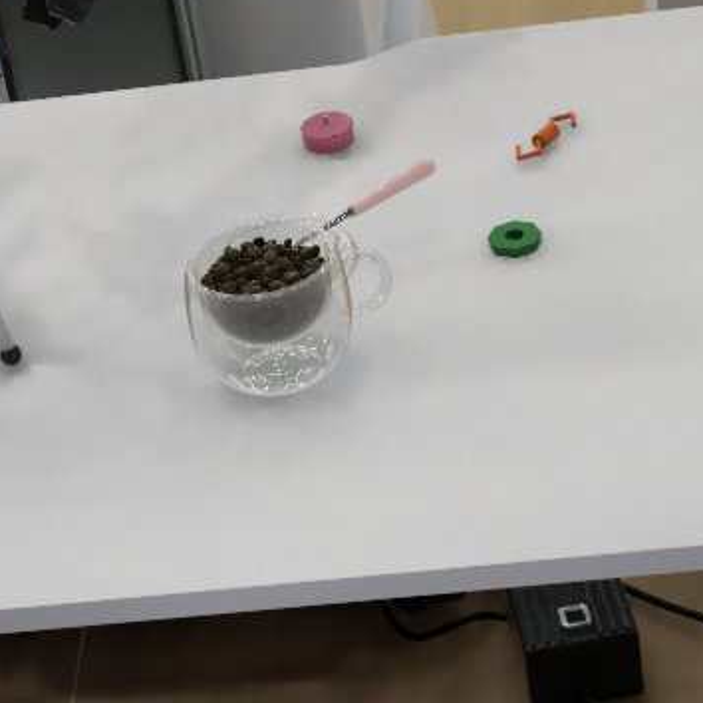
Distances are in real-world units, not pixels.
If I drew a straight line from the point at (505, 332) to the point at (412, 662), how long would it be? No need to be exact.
1.0 m
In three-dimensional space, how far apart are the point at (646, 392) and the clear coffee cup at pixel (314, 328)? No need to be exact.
0.2 m
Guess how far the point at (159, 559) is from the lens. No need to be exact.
1.6 m
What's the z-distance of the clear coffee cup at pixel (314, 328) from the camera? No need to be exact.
1.6 m
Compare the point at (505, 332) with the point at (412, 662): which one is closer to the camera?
The point at (505, 332)
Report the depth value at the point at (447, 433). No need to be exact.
1.6 m
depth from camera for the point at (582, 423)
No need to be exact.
1.6 m
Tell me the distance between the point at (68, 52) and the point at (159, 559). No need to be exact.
1.0 m
